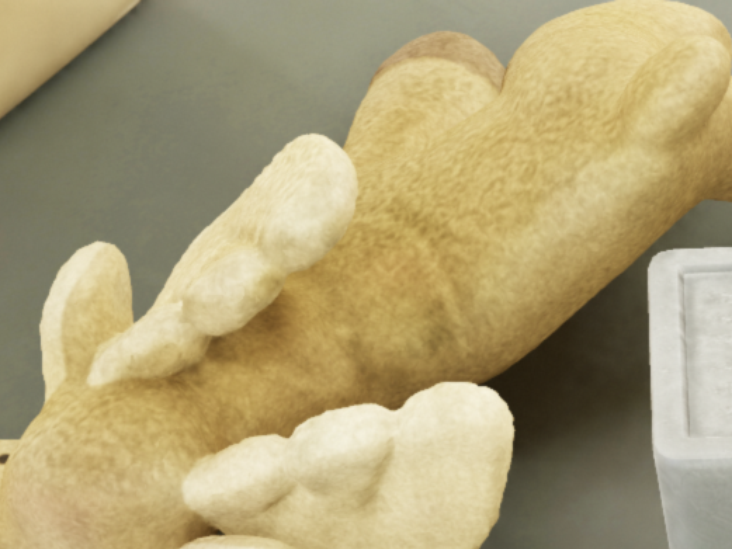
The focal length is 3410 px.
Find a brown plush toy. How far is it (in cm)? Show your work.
Location: (471, 261)
Edge pixels: (279, 153), (500, 503)
Size in pixels = √((500 − 279)² + (503 − 153)²) = 414 px
True size ≈ 7.7 cm
Distance = focal length × true size ÷ size in pixels = 3410 × 7.7 ÷ 414 = 63.4 cm
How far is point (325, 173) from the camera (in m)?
0.60
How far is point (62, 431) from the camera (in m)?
0.60
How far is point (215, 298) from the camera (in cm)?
60.2
